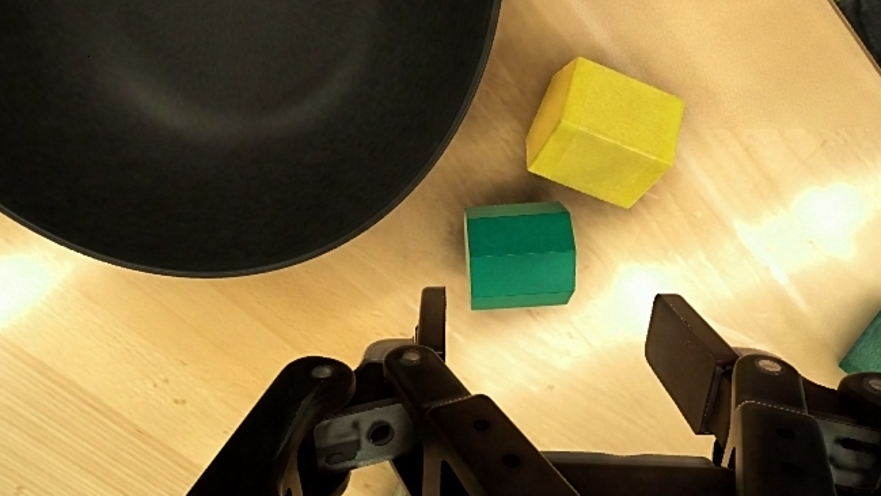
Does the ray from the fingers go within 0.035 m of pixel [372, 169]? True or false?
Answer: False.
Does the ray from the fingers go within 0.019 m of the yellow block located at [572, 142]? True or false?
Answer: False.
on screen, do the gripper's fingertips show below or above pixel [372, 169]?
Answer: Below.
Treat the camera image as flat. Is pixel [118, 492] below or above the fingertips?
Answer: Below.
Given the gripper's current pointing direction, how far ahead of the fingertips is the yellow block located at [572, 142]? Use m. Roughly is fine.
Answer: 0.03 m.
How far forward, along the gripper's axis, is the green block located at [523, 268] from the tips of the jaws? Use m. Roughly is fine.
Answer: 0.03 m.
